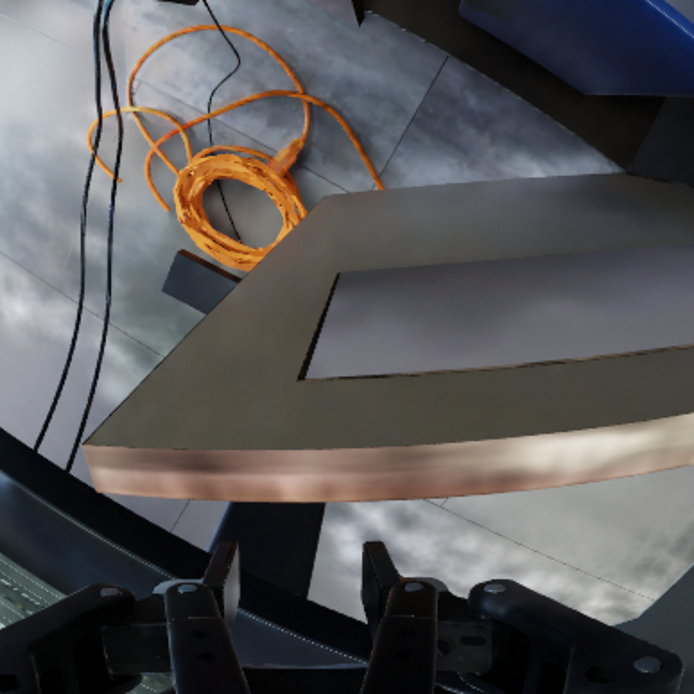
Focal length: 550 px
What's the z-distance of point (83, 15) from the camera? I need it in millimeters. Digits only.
805
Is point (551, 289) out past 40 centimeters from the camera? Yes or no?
no
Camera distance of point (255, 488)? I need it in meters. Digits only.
0.158
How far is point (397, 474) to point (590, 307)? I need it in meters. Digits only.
0.133
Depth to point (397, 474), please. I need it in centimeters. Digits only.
15.2
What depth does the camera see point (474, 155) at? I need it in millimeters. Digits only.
869
